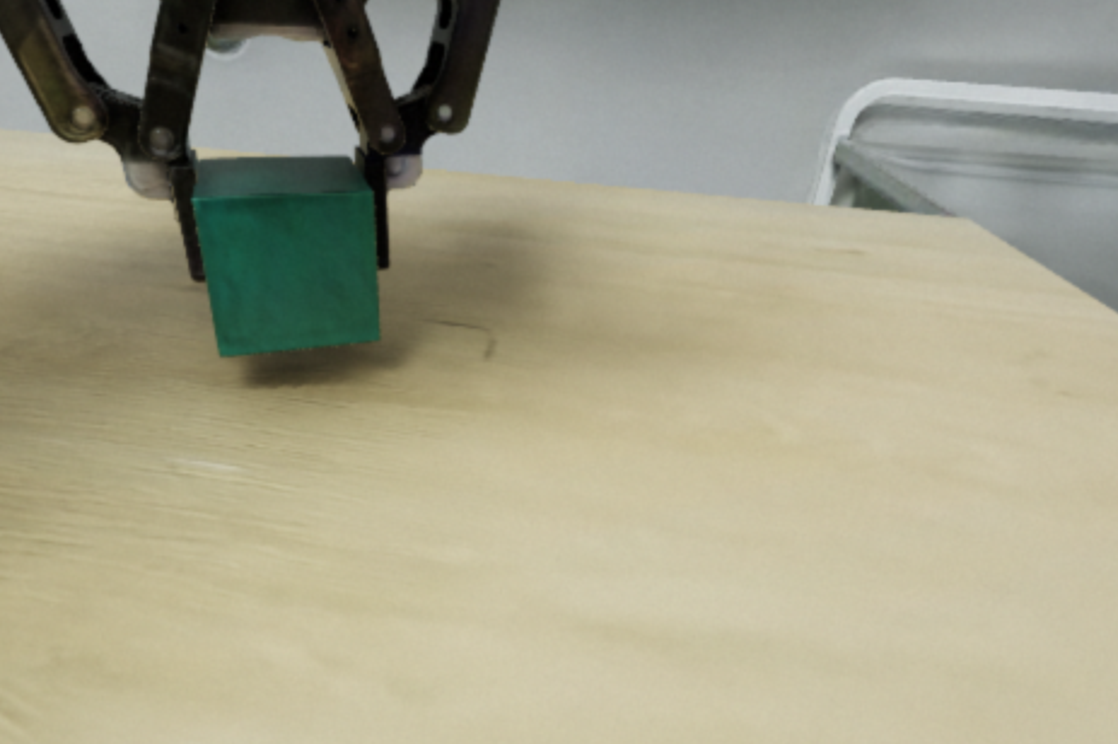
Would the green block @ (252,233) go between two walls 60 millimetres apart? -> yes
